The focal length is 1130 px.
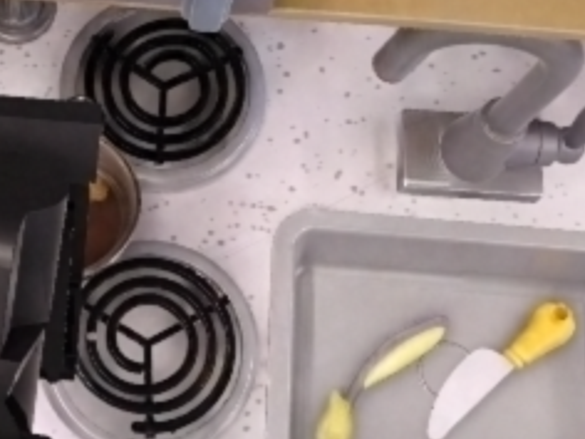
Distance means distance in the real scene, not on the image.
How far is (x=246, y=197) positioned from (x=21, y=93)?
160mm

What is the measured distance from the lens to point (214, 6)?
1.377 feet

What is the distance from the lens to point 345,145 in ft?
2.430

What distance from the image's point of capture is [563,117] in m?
0.772

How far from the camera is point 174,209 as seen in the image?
0.710 metres

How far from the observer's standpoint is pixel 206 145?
2.312ft

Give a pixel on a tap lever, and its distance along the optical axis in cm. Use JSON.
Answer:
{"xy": [576, 137], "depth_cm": 69.3}

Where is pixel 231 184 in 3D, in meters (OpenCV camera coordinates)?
(-0.039, -0.022, 0.721)

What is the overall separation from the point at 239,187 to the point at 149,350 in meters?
0.121

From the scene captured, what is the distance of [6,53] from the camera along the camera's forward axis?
0.717 metres

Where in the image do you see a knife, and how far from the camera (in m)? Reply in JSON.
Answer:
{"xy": [474, 368], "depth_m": 0.784}

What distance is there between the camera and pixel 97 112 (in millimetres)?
442

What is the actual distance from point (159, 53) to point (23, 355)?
37.8 centimetres

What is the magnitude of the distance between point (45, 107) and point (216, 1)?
0.270 ft

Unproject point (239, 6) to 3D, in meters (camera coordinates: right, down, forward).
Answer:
(-0.023, -0.092, 0.482)

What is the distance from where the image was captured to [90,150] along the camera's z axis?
435mm

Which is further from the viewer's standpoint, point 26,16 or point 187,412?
point 26,16
